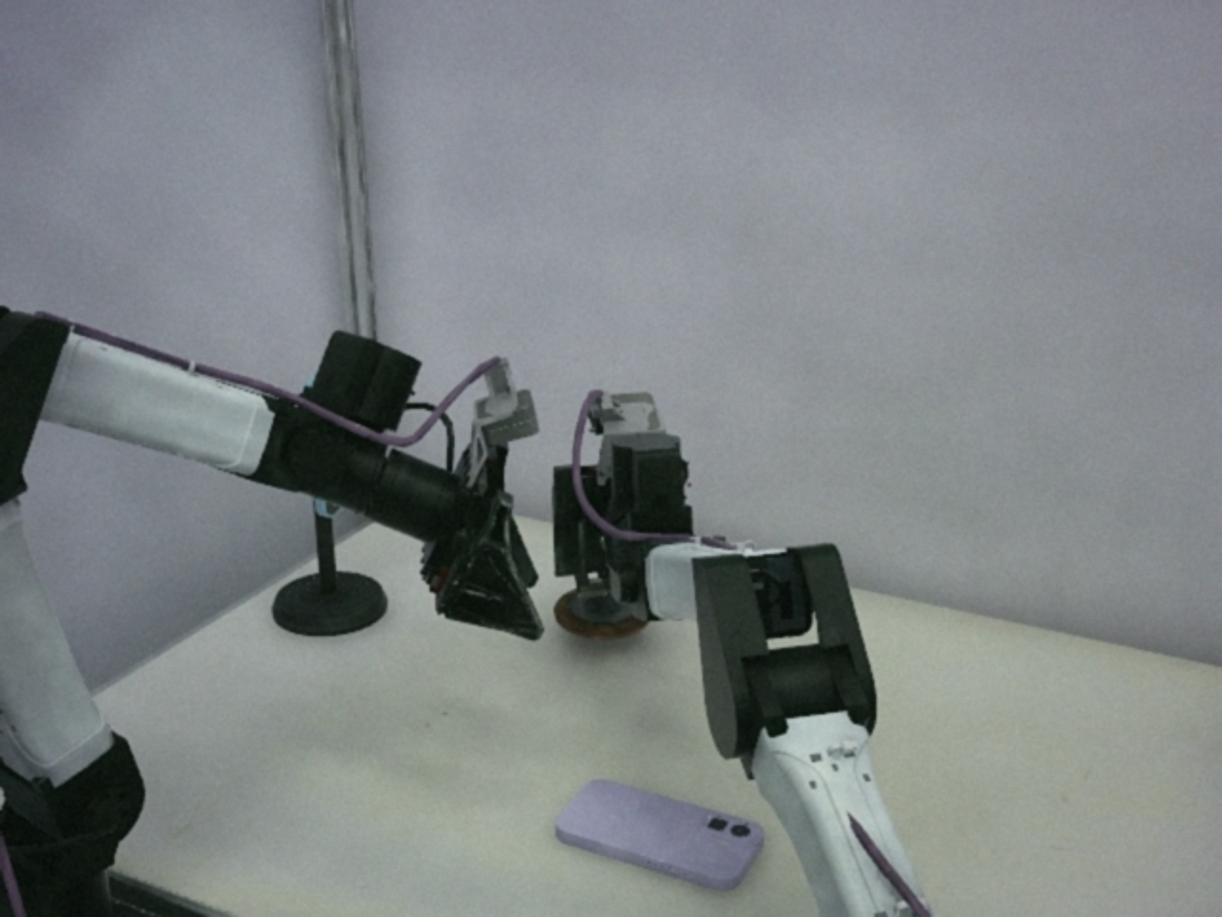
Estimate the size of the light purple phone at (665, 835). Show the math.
Physical size ≈ 15.5 cm
Edge pixels: (565, 807), (753, 861)
Size in the image = sqrt((753 - 565)^2 + (861 - 807)^2) = 196 px
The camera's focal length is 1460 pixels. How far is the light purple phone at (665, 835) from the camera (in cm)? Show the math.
Distance from the camera = focal length * physical size / size in the image = 1460 * 15.5 / 196 = 115.5 cm
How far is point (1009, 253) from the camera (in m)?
1.34
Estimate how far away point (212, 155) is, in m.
1.45
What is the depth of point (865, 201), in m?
1.39
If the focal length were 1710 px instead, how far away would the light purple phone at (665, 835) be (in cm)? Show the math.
Distance from the camera = focal length * physical size / size in the image = 1710 * 15.5 / 196 = 135.2 cm
